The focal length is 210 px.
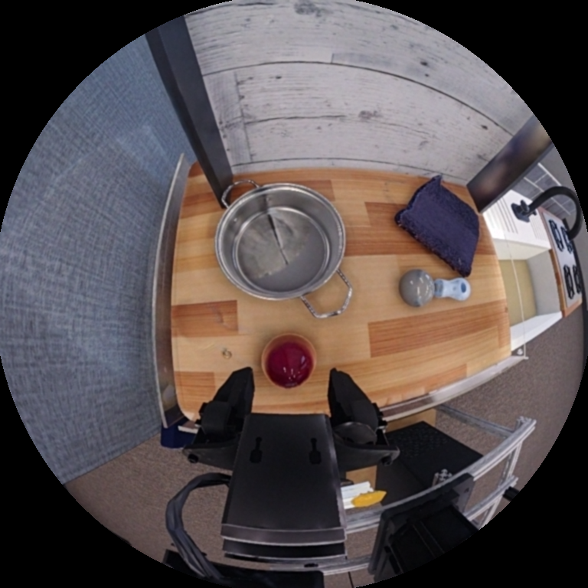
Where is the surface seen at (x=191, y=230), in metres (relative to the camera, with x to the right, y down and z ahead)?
(-0.101, -0.062, 0.181)

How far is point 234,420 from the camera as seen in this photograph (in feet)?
0.276

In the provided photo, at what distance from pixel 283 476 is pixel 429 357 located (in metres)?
0.178

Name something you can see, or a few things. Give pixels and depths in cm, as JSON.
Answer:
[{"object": "metal pot", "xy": [298, 252], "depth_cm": 17.5}, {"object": "purple towel", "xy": [431, 210], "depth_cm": 17.6}, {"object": "blue handled utensil", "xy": [415, 293], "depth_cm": 15.4}]

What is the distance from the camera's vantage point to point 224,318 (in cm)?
16.5

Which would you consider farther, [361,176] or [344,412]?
[361,176]

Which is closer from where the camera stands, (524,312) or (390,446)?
(390,446)

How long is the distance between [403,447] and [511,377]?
39.07 inches

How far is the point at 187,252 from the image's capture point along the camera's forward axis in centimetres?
17.6

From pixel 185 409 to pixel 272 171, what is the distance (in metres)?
0.250

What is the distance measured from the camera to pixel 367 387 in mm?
155

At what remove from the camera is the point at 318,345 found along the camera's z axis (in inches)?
6.35

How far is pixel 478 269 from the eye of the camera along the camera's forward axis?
0.577ft

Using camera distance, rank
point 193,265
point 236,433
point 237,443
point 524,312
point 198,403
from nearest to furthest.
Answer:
point 237,443
point 236,433
point 198,403
point 193,265
point 524,312

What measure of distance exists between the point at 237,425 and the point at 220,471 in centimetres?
84.5

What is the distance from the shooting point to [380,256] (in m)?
0.176

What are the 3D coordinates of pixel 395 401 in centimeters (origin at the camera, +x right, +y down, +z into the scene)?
(9.0, 9.6, 15.1)

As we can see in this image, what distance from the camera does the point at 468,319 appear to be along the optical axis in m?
0.165
